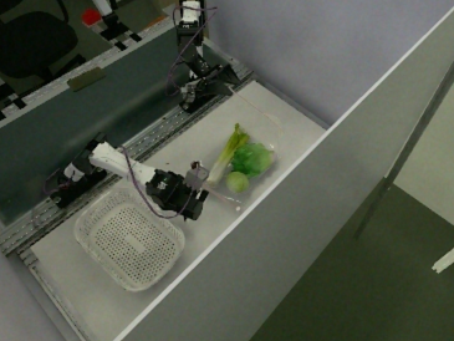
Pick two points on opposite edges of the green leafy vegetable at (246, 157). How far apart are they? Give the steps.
True size ≈ 14.4 cm
Opposite edges: (233, 153), (269, 165)
Apparent size = √((269 - 233)² + (165 - 153)²) = 38 px
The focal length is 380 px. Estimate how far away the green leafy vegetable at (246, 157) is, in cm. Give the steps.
Distance from the camera = focal length · true size / apparent size = 380 · 14.4 / 38 = 144.0 cm
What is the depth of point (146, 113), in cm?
166.1
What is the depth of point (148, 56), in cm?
187.2
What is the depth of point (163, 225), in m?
1.365
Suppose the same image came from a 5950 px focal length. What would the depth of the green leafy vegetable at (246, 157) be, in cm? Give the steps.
Distance from the camera = focal length · true size / apparent size = 5950 · 14.4 / 38 = 2254.7 cm
